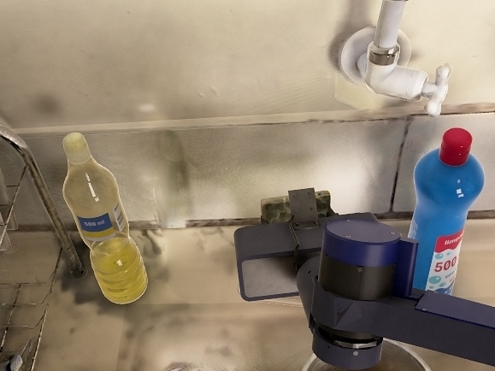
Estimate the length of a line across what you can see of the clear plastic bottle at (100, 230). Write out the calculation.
True size ≈ 5.6 cm
Edges: (81, 237), (128, 221)
Apparent size = √((128 − 81)² + (237 − 221)²) = 50 px
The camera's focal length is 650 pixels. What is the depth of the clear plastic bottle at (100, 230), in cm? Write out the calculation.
Depth = focal length × true size / apparent size = 650 × 5.6 / 50 = 72.8 cm
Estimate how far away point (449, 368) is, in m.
0.829
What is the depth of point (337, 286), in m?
0.445
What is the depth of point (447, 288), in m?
0.761
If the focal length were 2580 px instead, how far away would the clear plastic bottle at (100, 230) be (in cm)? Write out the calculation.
Depth = focal length × true size / apparent size = 2580 × 5.6 / 50 = 289.0 cm
